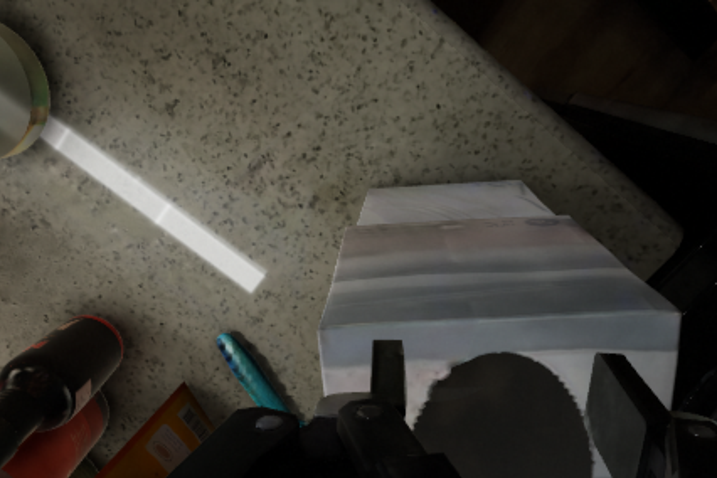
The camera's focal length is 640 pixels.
* **the spot at (704, 201) left or right of hand:** right
* **shift to point the fingers at the small dark bottle seen at (31, 403):** left 9.5 in, then down 4.2 in
* **Hand cam up/down from the gripper axis for the spot at (406, 140):** up
* **remaining fingertip advance to the small dark bottle seen at (31, 403):** 7.2 in
